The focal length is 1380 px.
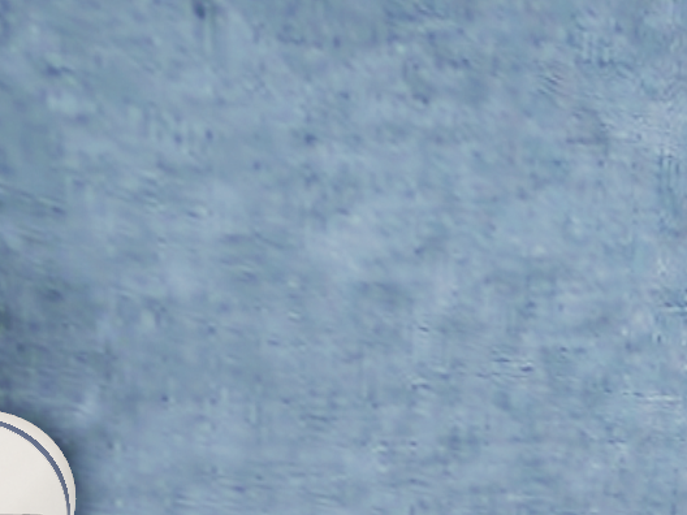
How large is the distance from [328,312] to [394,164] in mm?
49

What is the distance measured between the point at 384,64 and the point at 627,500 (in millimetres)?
151

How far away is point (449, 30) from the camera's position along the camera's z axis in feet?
1.29

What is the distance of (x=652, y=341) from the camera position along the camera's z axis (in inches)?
16.02

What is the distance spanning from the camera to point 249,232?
41.1 centimetres

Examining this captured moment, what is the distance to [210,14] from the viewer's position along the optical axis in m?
0.40

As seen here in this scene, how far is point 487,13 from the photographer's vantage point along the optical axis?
39.3 cm

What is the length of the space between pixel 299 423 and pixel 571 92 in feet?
0.42

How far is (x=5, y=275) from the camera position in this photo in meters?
0.42

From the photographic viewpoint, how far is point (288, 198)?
0.41 metres

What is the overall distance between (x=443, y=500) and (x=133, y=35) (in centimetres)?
16.6

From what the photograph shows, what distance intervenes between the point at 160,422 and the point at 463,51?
0.473 feet

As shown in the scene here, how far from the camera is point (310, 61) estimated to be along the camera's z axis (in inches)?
15.74

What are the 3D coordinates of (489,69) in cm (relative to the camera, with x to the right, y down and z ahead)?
(4.2, -5.4, 39.6)

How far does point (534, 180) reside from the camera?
1.315ft

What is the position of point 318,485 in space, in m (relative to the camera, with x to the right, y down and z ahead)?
(-0.008, 0.070, 0.424)

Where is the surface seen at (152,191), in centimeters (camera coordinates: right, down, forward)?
(-5.6, -1.9, 41.1)

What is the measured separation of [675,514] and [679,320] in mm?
61
